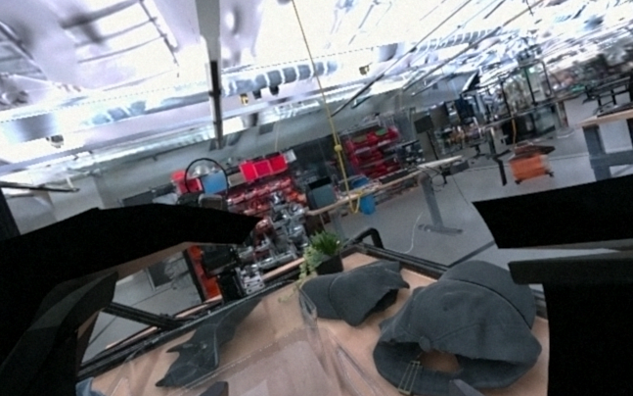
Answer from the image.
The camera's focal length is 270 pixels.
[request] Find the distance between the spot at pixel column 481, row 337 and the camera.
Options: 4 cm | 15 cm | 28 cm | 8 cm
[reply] 28 cm
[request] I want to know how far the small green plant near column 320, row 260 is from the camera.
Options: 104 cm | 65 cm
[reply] 65 cm
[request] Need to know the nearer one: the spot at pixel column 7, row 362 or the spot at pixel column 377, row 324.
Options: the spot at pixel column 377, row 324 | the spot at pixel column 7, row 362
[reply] the spot at pixel column 7, row 362
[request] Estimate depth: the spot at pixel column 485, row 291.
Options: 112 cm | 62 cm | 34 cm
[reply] 34 cm
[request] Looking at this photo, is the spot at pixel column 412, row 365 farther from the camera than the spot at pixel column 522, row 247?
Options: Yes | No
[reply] Yes
